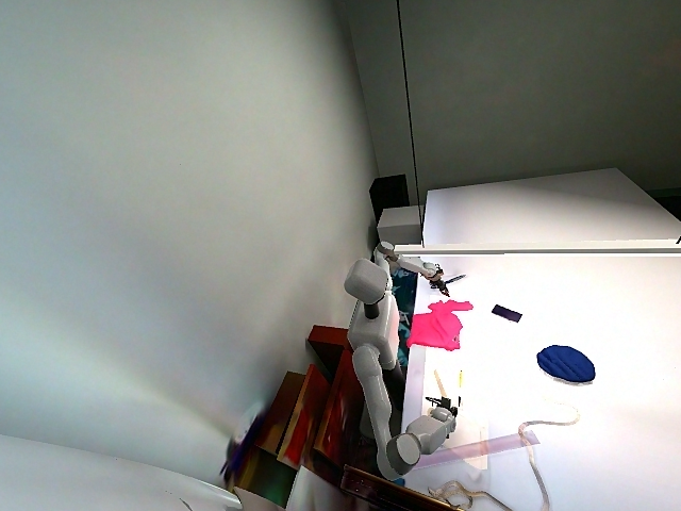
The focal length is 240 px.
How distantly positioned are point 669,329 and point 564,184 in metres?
1.70

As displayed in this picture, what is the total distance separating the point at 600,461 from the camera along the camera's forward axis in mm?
1013

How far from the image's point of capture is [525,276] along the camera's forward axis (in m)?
1.79

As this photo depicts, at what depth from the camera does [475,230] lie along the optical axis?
91.45 inches

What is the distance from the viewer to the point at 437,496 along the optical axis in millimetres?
1063

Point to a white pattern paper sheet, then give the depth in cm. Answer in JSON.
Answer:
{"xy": [472, 390], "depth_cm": 133.6}

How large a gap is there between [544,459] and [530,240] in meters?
1.58

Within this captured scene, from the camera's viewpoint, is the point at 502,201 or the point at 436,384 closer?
the point at 436,384

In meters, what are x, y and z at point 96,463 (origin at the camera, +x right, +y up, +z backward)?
(-0.702, -0.598, -0.689)

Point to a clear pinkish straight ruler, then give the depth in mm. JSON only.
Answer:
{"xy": [446, 456], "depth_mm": 1162}

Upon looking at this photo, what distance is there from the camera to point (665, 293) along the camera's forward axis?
1427 mm

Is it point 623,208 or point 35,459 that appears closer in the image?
point 35,459

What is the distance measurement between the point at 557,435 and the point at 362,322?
1033mm

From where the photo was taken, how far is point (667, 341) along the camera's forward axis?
4.111 feet

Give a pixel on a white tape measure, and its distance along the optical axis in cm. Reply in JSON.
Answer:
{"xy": [546, 505], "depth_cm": 96.4}

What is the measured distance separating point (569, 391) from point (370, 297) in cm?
120.7

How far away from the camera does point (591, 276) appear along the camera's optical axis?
1639 mm

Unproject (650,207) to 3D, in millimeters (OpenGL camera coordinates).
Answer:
(2499, 390, -1933)

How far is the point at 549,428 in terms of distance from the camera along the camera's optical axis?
3.718 ft

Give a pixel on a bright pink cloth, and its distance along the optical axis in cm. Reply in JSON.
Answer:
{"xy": [428, 332], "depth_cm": 166.3}
